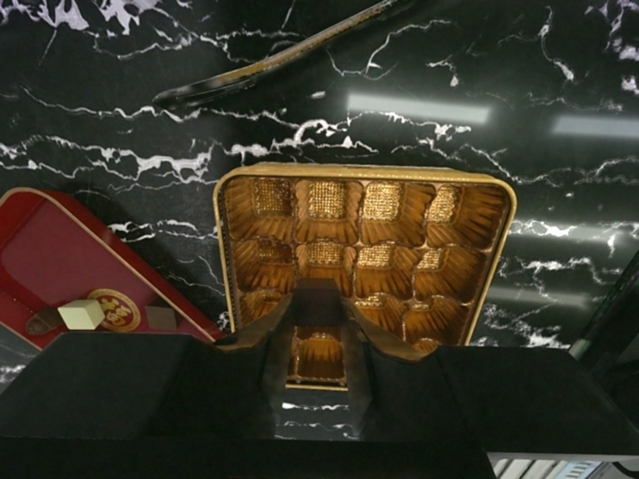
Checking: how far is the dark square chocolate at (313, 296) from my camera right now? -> 13.7 centimeters
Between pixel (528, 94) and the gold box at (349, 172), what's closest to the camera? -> the gold box at (349, 172)
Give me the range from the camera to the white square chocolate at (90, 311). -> 23.6 centimeters
